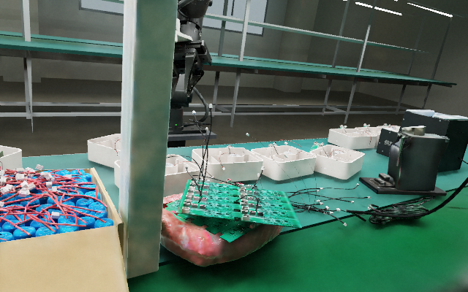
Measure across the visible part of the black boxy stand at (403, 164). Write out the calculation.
True span ≈ 13.9 cm
Opposite edges: (402, 194), (405, 127)
Apparent span = √((405 − 402)² + (194 − 127)²) = 67 px
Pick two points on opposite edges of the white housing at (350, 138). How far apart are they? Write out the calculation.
True span ≈ 14.5 cm
Opposite edges: (329, 132), (374, 145)
Apparent span = √((374 − 329)² + (145 − 132)²) = 47 px
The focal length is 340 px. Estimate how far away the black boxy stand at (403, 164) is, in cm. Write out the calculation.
Distance = focal length × true span ÷ apparent span = 340 × 13.9 ÷ 67 = 70.5 cm
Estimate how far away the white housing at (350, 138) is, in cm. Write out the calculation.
Distance = focal length × true span ÷ apparent span = 340 × 14.5 ÷ 47 = 104.9 cm
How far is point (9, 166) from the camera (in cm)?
55.7
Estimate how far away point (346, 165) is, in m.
0.724
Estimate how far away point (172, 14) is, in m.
0.302
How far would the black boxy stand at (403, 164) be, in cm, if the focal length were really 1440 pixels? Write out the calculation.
Distance = focal length × true span ÷ apparent span = 1440 × 13.9 ÷ 67 = 298.7 cm
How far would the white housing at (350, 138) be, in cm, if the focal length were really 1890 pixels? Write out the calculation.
Distance = focal length × true span ÷ apparent span = 1890 × 14.5 ÷ 47 = 583.1 cm
